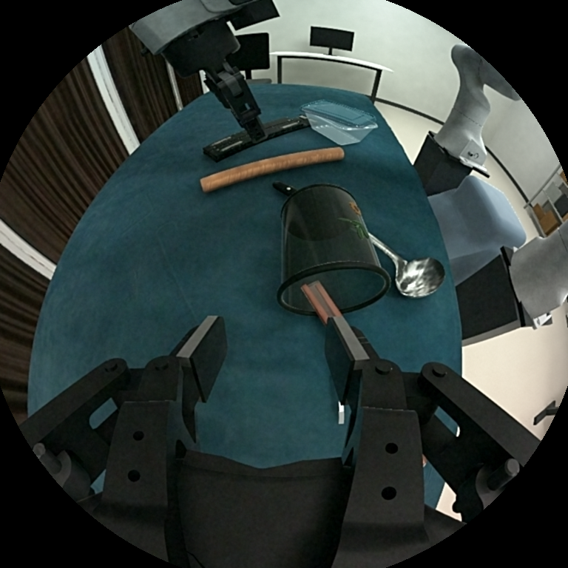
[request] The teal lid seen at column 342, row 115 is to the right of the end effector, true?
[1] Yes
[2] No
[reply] 1
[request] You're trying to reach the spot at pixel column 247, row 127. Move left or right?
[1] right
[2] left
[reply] 2
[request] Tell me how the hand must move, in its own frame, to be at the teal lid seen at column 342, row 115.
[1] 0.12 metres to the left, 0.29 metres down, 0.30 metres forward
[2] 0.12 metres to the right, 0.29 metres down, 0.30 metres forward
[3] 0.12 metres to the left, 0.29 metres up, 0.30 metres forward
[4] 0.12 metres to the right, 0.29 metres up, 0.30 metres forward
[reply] 4
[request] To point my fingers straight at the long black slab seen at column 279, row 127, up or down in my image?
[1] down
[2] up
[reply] 2
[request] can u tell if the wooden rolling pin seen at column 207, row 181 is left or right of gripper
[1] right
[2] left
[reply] 2
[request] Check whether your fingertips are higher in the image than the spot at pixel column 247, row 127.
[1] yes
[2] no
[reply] 2
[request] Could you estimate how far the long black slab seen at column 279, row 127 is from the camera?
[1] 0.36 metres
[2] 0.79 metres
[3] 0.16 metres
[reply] 1
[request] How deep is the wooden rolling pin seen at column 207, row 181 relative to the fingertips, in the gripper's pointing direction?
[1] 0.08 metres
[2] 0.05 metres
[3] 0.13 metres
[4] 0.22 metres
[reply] 4
